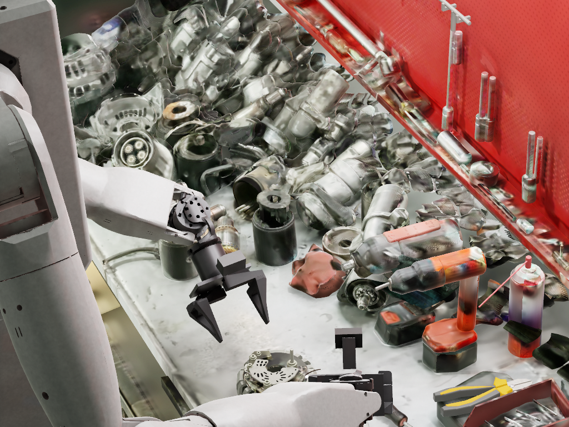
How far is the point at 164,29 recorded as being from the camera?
3.62 meters

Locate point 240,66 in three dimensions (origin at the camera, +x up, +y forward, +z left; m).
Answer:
(0.308, 3.428, 0.093)

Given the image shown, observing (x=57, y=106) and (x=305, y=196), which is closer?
(x=57, y=106)

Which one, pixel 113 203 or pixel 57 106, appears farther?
pixel 113 203

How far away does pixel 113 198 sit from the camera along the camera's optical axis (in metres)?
2.72

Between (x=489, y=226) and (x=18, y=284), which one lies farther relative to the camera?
(x=489, y=226)

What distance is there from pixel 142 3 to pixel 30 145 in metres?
1.79

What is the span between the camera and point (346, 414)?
2.32 meters

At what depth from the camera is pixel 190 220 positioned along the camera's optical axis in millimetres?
2756

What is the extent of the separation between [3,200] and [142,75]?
1.51 meters

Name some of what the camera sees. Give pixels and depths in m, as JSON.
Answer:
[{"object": "spray can", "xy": [525, 277], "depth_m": 2.706}, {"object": "grey cordless impact driver", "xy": [380, 254], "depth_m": 2.714}]

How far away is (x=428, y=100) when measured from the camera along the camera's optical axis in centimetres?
322.0

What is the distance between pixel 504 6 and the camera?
111.24 inches

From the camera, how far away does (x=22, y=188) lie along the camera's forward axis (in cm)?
197.3

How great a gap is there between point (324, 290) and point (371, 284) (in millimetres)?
112

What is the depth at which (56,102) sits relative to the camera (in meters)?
2.15

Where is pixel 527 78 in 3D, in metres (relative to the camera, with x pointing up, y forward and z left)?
(0.235, 2.827, -0.422)

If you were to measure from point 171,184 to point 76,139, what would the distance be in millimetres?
573
